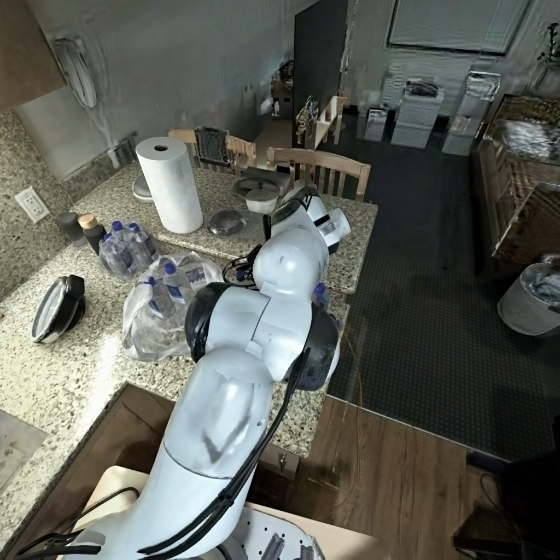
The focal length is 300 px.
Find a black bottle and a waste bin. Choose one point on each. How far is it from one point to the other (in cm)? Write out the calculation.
Black bottle: pixel (91, 234), depth ≈ 103.3 cm
Waste bin: pixel (514, 308), depth ≈ 188.9 cm
Difference in the image plane ≈ 213.4 cm
Depth difference = 188.9 - 103.3 = 85.6 cm
Straight-line distance = √(difference in the image plane² + depth difference²) = √(213.4² + 85.6²) = 229.9 cm
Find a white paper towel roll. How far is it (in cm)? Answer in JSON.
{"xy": [170, 158], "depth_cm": 92.1}
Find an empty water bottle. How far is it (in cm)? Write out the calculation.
Location: (183, 294)
Edges: (169, 293), (189, 283)
Apparent size = √((189 - 169)² + (293 - 283)²) = 22 px
True size ≈ 7.1 cm
Distance from the camera = focal length × true size / apparent size = 300 × 7.1 / 22 = 96.8 cm
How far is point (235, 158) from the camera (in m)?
1.501
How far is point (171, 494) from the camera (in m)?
0.294
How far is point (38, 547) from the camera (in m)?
0.778
